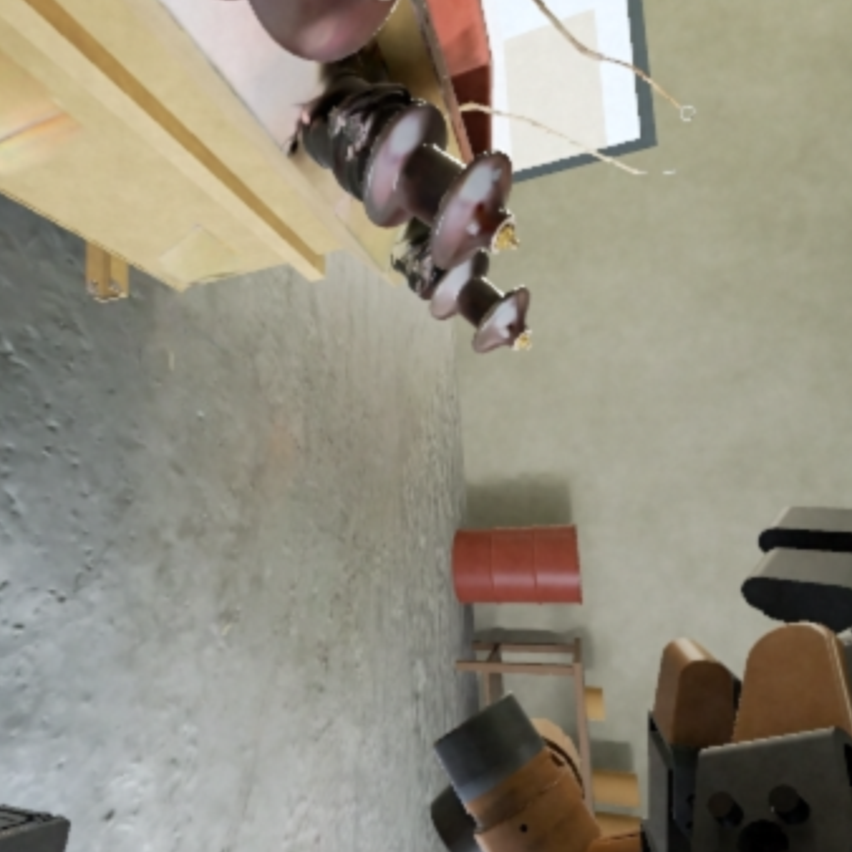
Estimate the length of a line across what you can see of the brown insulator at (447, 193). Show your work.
True size ≈ 17.2 cm
Opposite edges: (370, 141), (501, 230)
Size in the image = √((501 − 370)² + (230 − 141)²) = 158 px
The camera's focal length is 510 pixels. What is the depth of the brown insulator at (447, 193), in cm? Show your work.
Depth = focal length × true size ÷ size in the image = 510 × 17.2 ÷ 158 = 55.5 cm
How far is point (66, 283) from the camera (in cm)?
100.2
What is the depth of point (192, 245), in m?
1.024
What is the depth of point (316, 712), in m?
1.774
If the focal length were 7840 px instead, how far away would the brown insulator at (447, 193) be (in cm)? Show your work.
Depth = focal length × true size ÷ size in the image = 7840 × 17.2 ÷ 158 = 853.5 cm
